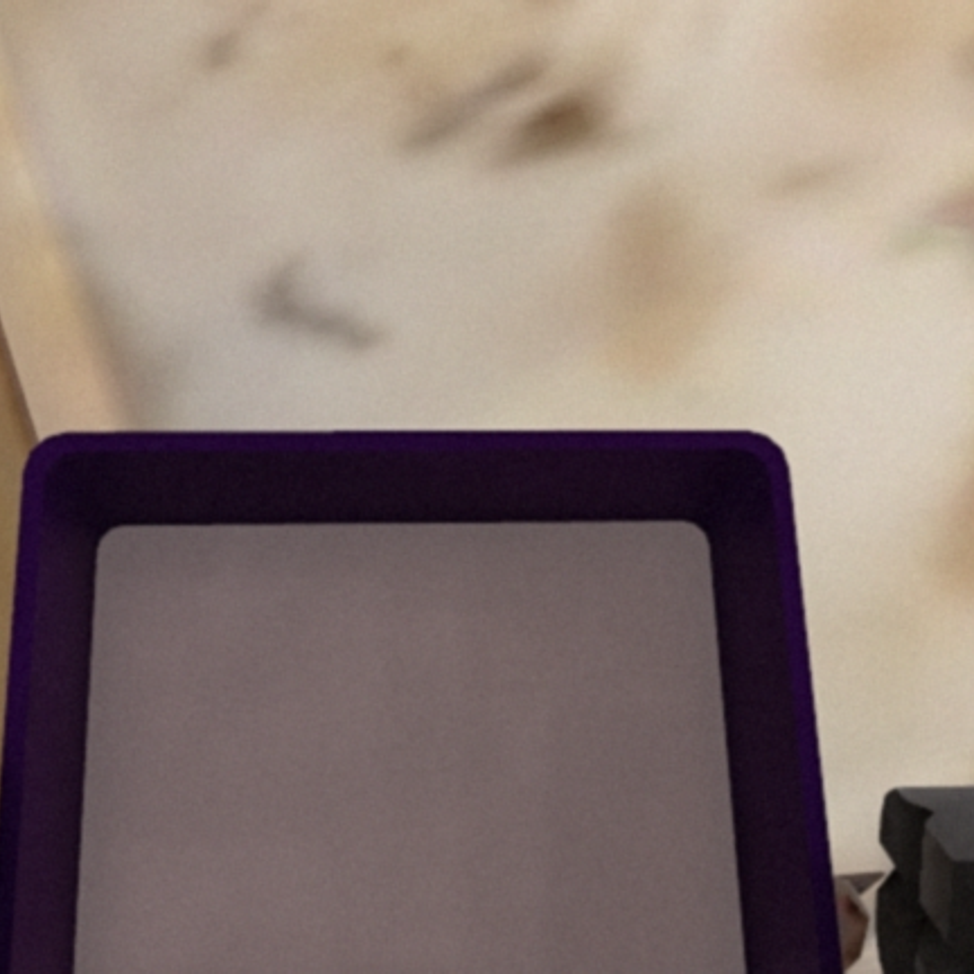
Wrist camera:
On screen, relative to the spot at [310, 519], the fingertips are lower.
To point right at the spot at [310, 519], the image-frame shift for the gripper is up.
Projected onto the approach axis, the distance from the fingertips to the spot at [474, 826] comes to 0.8 inches.
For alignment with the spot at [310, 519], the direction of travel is left.
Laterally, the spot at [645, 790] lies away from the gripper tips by 0.8 inches right.
